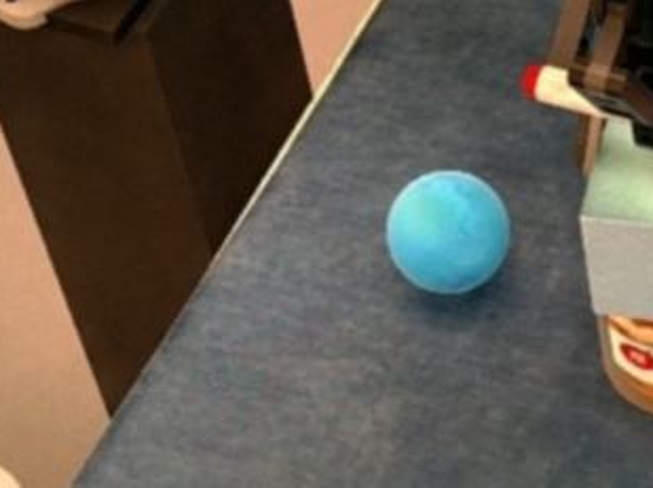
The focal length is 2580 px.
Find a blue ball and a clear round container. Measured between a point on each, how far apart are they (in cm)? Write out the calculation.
Blue ball: pixel (440, 227), depth ≈ 126.5 cm
Clear round container: pixel (637, 381), depth ≈ 122.4 cm
Difference in the image plane ≈ 11.6 cm
Depth difference = 126.5 - 122.4 = 4.1 cm
Total distance = √(difference in the image plane² + depth difference²) = √(11.6² + 4.1²) = 12.3 cm
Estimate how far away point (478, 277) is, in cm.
127.9
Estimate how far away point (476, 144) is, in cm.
137.2
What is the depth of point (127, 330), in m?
1.74
